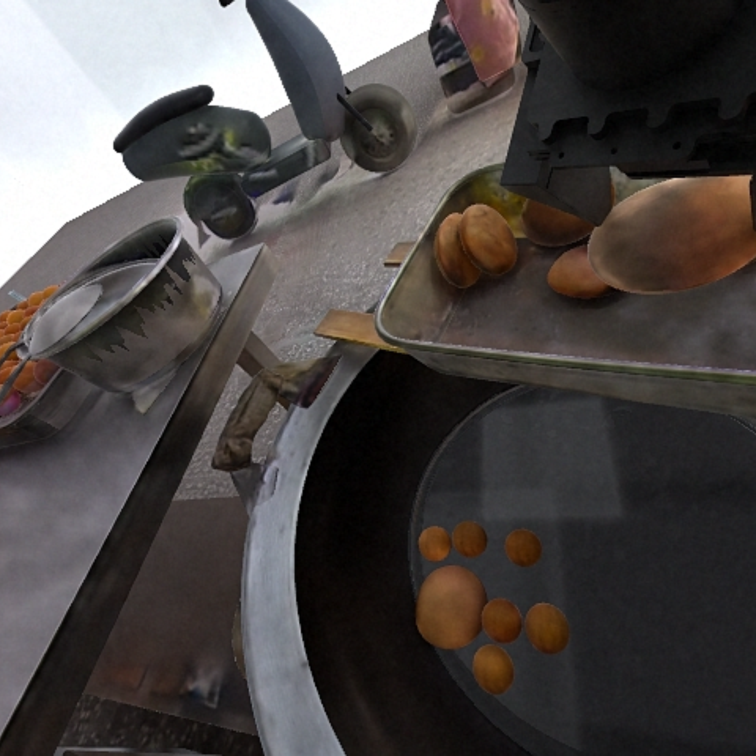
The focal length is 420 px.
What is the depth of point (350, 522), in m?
0.486
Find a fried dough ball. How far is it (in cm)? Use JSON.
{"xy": [493, 670], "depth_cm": 38.2}
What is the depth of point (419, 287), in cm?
43.0
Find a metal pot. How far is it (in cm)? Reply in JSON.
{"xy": [164, 322], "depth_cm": 41.2}
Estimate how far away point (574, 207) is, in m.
0.217
